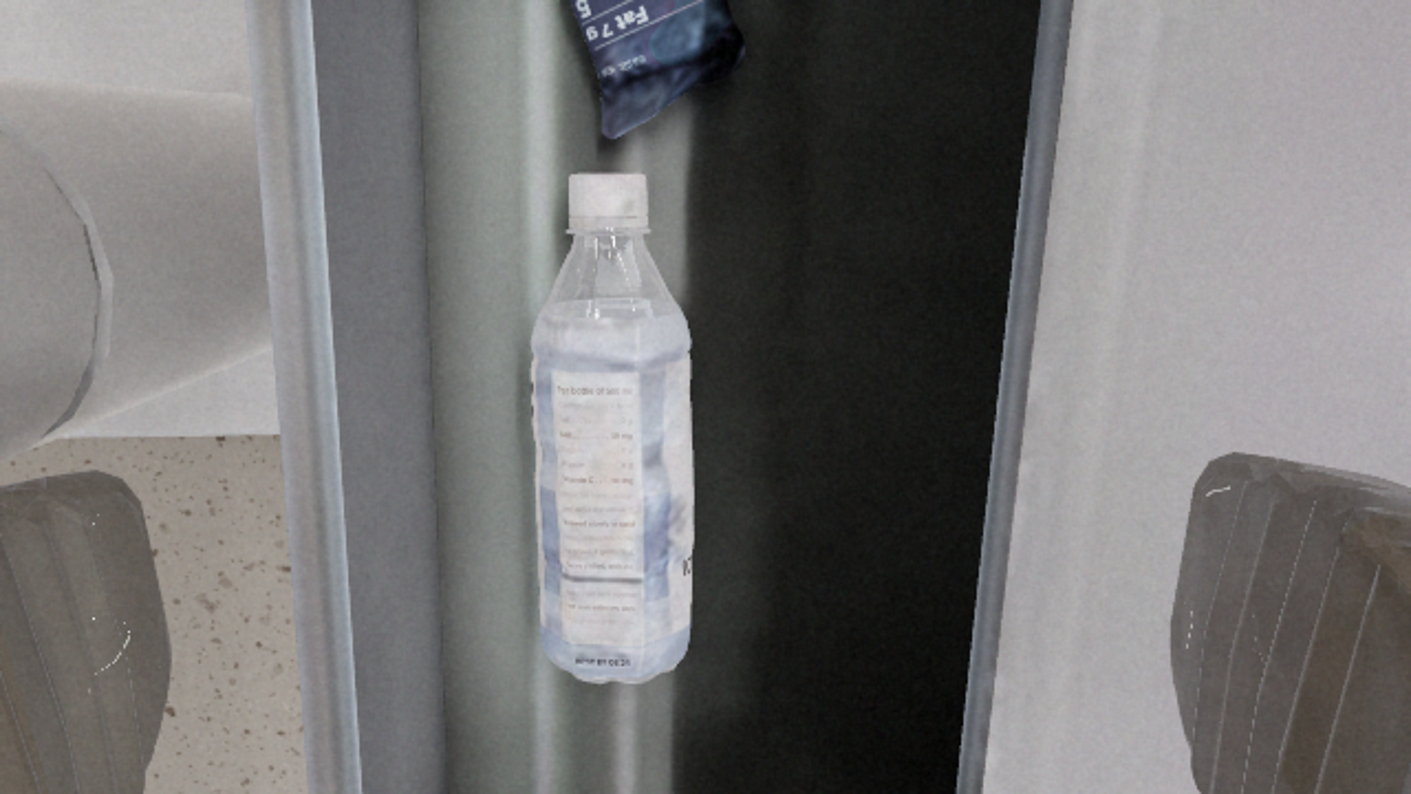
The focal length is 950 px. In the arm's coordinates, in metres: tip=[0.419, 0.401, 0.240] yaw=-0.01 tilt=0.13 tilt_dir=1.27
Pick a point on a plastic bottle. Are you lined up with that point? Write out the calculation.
Plastic bottle: pixel (600, 342)
Spot straight below the gripper: (668, 253)
Error right in the picture ≈ -0.025 m
Error up in the picture ≈ -0.027 m
Picture right, in the arm's axes = (cos(yaw), sin(yaw)) = (cos(-0.01), sin(-0.01)) = (1.000, -0.010)
Picture up, in the arm's axes = (-sin(yaw), cos(yaw)) = (0.010, 1.000)
Move = error right × picture right + error up × picture up = -0.025 × (1.000, -0.010) + (-0.027) × (0.010, 1.000) = (-0.025, -0.027) m
Target = tip + move = (0.419, 0.401) + (-0.025, -0.027) = (0.394, 0.374) m
Length of the move = √((-0.025)² + (-0.027)²) = 0.037 m
Lined up (within 0.02 m)? 0.037 ≥ 0.02, so no
